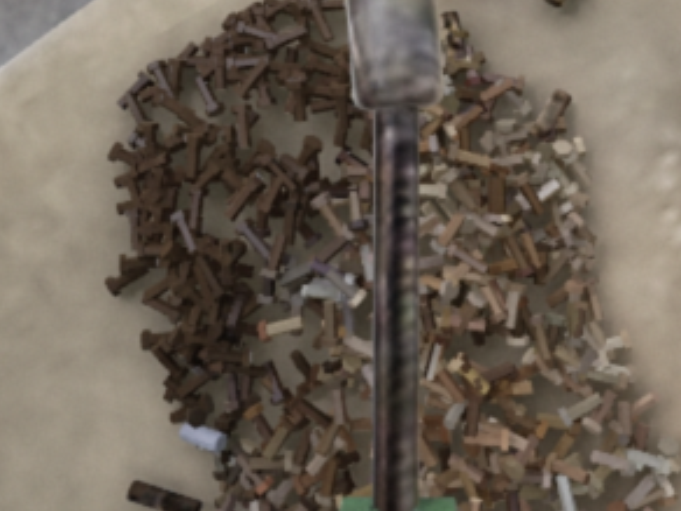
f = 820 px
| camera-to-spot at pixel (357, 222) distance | 223 mm |
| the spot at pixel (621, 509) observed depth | 232 mm |
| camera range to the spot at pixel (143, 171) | 243 mm |
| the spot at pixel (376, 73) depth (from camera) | 133 mm |
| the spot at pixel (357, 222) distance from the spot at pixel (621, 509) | 107 mm |
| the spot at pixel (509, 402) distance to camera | 232 mm |
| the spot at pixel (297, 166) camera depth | 228 mm |
